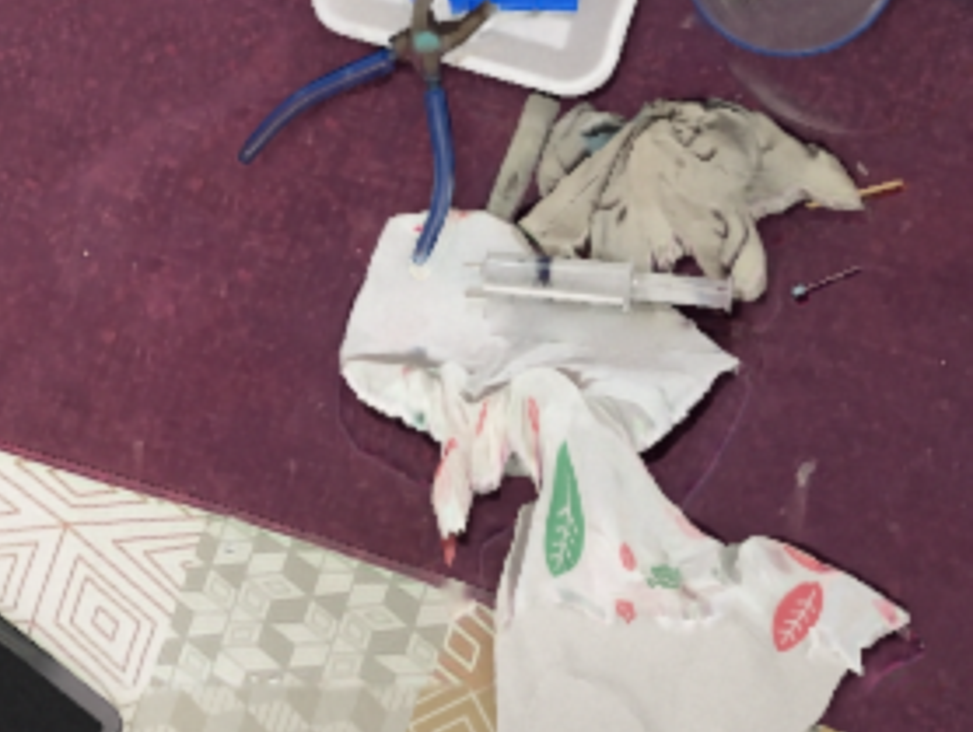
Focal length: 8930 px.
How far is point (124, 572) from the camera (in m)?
4.488
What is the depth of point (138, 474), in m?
4.501
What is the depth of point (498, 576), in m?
4.466
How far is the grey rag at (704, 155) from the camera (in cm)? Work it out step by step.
Physical size ≈ 8.5 cm
Edges: (681, 255), (718, 98)
Size in pixels = √((718 − 681)² + (255 − 98)²) = 161 px
Depth = focal length × physical size / size in pixels = 8930 × 8.5 / 161 = 471.5 cm
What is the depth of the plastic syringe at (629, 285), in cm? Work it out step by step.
Physical size ≈ 13.1 cm
Edges: (474, 262), (730, 300)
Size in pixels = √((730 − 474)² + (300 − 262)²) = 259 px
Depth = focal length × physical size / size in pixels = 8930 × 13.1 / 259 = 451.7 cm
